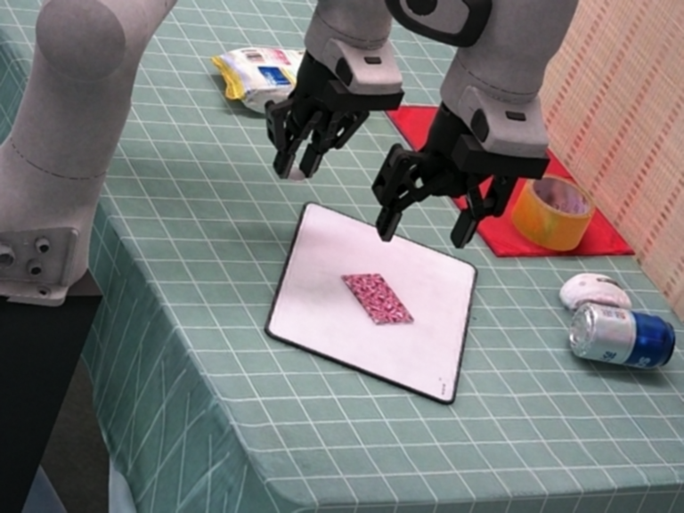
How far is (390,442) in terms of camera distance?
100.09 inches

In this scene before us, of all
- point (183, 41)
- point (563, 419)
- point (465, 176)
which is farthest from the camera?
point (183, 41)

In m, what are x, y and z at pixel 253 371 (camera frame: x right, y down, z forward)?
(-0.096, 0.125, 2.557)

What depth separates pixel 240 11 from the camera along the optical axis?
320.3 cm

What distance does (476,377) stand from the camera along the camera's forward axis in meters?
2.699

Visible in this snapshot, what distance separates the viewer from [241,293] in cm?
266.8

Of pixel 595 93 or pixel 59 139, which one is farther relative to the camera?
pixel 595 93

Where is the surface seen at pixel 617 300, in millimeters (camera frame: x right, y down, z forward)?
(337, 54, 2886)

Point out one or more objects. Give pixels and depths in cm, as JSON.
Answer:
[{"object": "yellow tape roll", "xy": [540, 207], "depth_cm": 295.3}, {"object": "pink card", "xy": [379, 294], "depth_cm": 275.3}]

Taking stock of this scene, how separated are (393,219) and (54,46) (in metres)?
0.371

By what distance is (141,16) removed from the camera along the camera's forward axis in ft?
7.629

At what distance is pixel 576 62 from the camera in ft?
10.424

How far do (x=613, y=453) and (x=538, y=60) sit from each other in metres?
0.626

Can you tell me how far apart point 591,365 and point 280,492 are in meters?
0.544

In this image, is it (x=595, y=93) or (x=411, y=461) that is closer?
(x=411, y=461)

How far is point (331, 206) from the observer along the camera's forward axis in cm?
288.5

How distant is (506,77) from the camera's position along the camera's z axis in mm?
2217

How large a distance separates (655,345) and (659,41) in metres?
0.452
